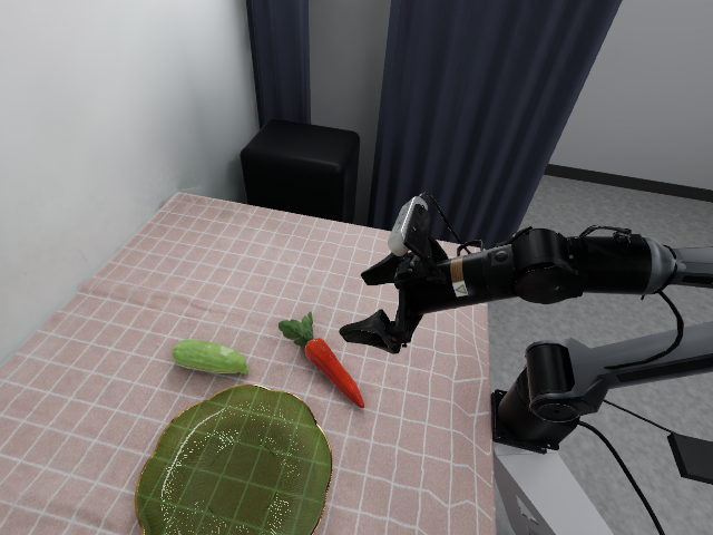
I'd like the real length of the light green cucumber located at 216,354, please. about 12.0 centimetres
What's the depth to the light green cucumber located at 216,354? about 63.1 centimetres
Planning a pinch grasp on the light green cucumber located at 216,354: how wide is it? about 4.8 centimetres
